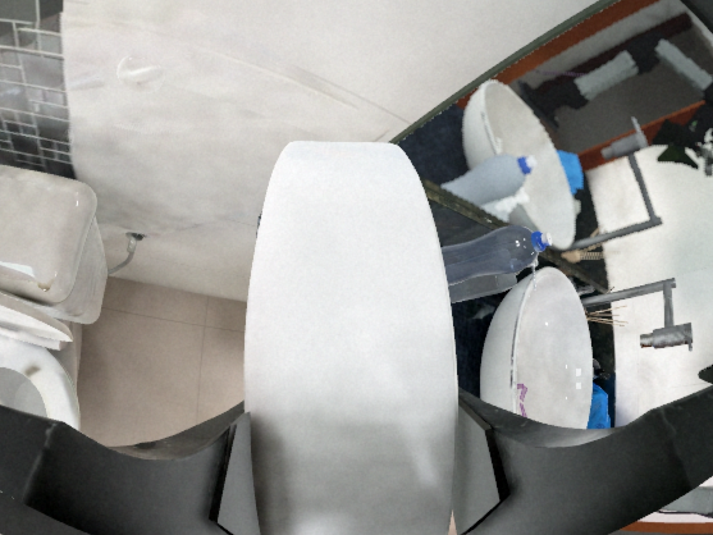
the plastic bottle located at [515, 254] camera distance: 16.5 inches.
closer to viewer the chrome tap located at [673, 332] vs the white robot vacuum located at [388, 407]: The white robot vacuum.
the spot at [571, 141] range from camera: 12.0 inches.
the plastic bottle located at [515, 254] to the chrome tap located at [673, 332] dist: 13.6 inches.
